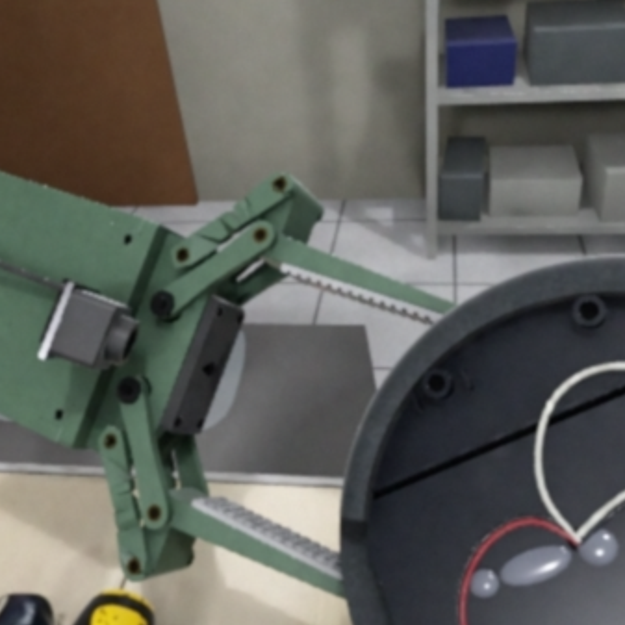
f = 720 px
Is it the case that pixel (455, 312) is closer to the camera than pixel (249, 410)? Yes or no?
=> yes
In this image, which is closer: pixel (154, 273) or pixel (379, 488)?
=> pixel (379, 488)
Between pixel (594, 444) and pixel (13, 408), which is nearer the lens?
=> pixel (594, 444)
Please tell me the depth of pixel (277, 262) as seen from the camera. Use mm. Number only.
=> 270
